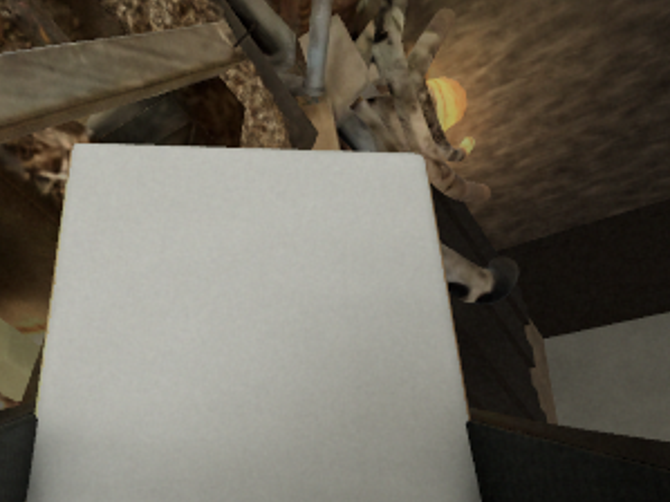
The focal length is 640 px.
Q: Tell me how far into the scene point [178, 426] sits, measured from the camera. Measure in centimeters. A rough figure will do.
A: 7 cm.
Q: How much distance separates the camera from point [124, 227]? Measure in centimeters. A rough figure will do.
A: 8 cm.
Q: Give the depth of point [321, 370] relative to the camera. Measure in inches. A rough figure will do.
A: 3 in.
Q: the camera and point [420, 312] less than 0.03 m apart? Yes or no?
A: No.
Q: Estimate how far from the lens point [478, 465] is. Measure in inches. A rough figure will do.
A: 3 in.
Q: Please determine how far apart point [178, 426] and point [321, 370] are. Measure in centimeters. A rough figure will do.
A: 2 cm.
